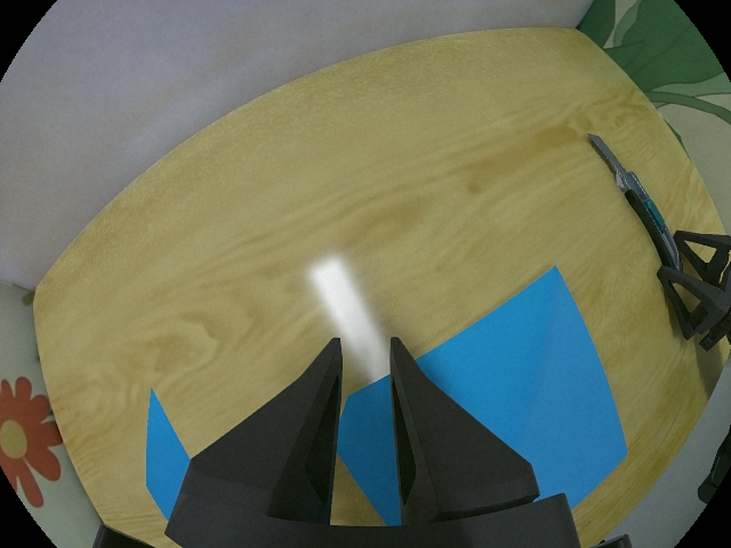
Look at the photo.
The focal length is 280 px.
(1) Am I, at my fingertips, closer than 21 centimeters to the spot at <459, 6>?
A. No
B. Yes
Solution: A
(2) How should I move, left or right, to get my gripper in line with the spot at <281, 63>?
A. left
B. right
Solution: A
(3) How far does the hand need to go straight ahead to be even with the spot at <584, 346>?
A. 4.0 centimeters
B. 6.9 centimeters
Solution: A
(4) Going by the picture from the wrist, should the gripper shift up or shift down to point at the spot at <584, 346>?
A. down
B. up
Solution: A
